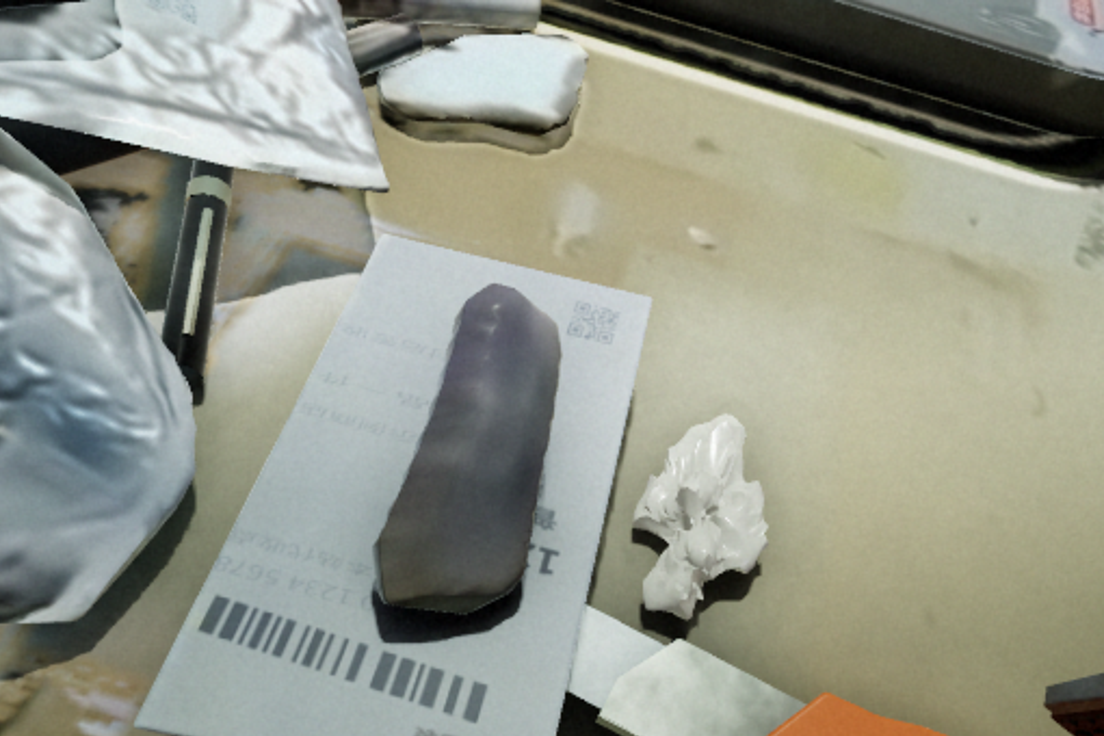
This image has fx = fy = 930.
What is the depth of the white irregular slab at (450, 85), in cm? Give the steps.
Physical size ≈ 6.4 cm
Opposite edges: (377, 85), (580, 85)
Size in pixels = 580 − 377 = 203 px
Distance = focal length × physical size ÷ size in pixels = 930 × 6.4 ÷ 203 = 29.3 cm
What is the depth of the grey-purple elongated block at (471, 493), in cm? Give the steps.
Physical size ≈ 6.3 cm
Opposite edges: (429, 610), (539, 308)
Size in pixels = √((539 − 429)² + (610 − 308)²) = 321 px
Distance = focal length × physical size ÷ size in pixels = 930 × 6.3 ÷ 321 = 18.3 cm
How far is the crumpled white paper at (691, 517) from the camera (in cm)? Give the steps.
Physical size ≈ 3.1 cm
Opposite edges: (634, 526), (761, 508)
Size in pixels = √((761 − 634)² + (526 − 508)²) = 128 px
Distance = focal length × physical size ÷ size in pixels = 930 × 3.1 ÷ 128 = 22.5 cm
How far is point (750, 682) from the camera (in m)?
0.193
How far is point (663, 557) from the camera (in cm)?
21.3
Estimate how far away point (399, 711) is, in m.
0.163
